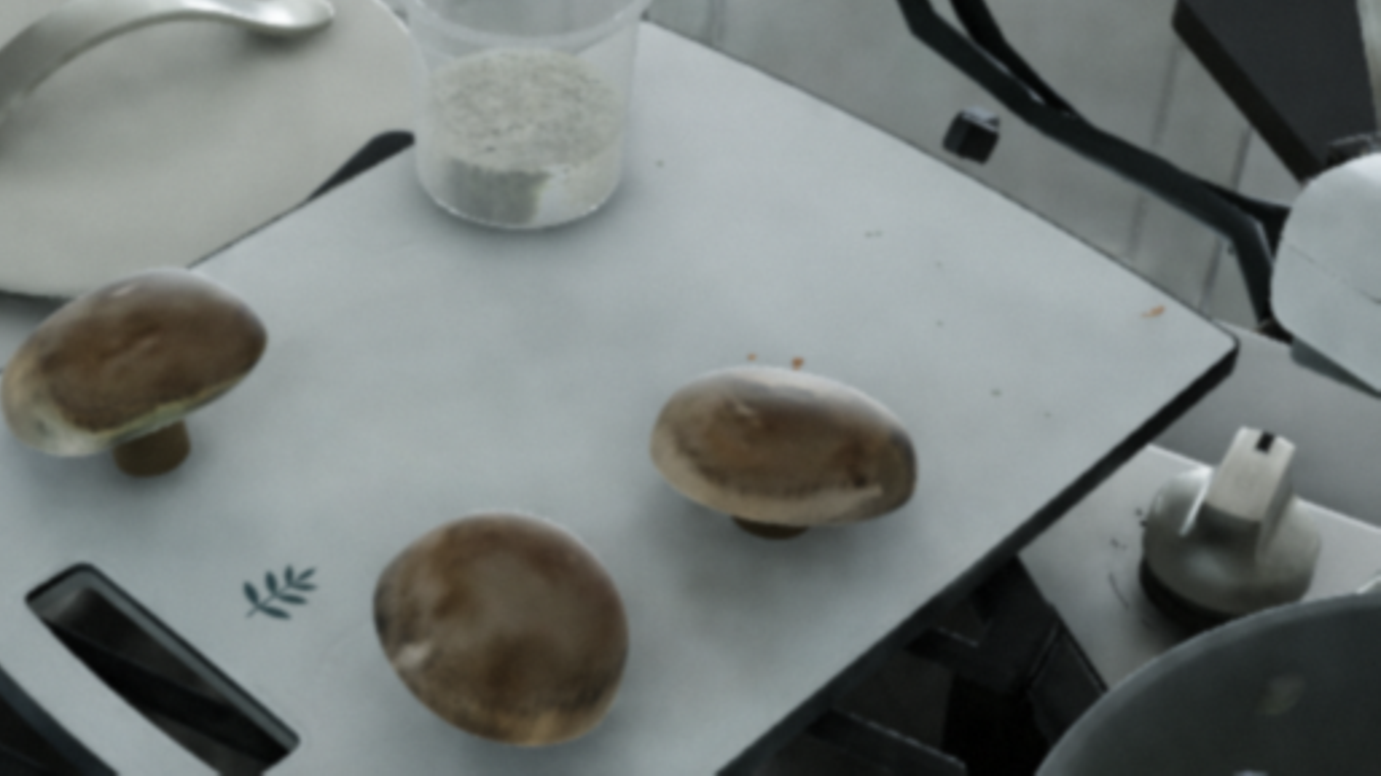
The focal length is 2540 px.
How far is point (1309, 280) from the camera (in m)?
0.295
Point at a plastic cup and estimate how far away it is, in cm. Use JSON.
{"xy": [557, 119], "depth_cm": 67.4}
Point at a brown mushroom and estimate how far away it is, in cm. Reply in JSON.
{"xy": [498, 589], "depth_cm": 52.6}
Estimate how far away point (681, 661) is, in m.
0.575
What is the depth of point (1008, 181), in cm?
200.5
